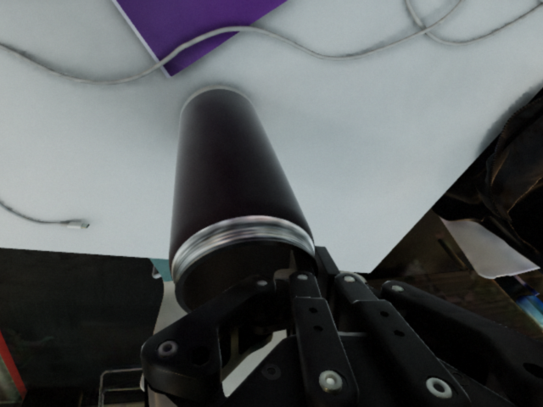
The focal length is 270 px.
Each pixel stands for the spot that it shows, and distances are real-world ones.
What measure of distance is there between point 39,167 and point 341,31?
0.352m

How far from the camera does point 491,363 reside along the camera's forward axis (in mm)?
90

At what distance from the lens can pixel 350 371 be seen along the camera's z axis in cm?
6.9

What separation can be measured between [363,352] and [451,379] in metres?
0.022

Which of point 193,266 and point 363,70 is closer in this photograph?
point 193,266

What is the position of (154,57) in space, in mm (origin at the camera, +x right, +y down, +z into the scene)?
(-105, -132, 238)

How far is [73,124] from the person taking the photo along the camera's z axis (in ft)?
0.876

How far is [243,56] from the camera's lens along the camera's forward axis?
10.47 inches

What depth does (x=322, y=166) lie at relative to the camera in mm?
377

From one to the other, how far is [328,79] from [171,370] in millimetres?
305

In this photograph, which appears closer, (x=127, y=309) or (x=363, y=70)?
(x=363, y=70)

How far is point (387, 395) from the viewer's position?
0.072m

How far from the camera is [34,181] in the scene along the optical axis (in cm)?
29.5

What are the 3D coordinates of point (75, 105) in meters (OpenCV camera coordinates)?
(-0.195, -0.097, 0.257)

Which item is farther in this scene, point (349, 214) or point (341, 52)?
point (349, 214)

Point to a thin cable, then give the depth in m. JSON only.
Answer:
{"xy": [413, 13], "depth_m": 0.273}

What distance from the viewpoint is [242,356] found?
10.6 cm

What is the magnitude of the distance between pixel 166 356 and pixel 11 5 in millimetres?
296
